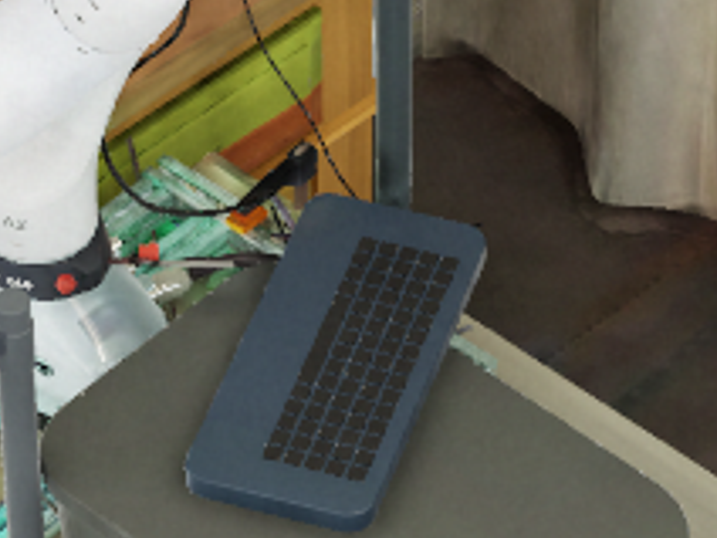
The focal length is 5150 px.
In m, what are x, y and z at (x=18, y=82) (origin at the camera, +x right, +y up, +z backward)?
(-0.291, 0.160, -4.416)

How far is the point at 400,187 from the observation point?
466.6cm

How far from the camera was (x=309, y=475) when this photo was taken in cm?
441.5

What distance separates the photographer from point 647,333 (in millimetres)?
5868

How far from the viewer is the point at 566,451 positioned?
14.662 feet

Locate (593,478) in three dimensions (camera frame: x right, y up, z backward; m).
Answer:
(0.203, -0.181, -4.447)

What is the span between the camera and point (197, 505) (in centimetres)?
442.3

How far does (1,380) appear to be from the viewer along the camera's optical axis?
4344mm

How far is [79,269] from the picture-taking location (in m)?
4.632

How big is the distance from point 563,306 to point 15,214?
55.96 inches

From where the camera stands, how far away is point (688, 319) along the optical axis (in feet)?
19.301

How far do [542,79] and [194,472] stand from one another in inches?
65.99

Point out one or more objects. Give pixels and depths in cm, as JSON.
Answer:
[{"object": "keyboard", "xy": [326, 434], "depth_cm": 444.7}]

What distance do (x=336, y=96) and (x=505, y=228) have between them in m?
0.772

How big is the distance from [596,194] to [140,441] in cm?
153.0
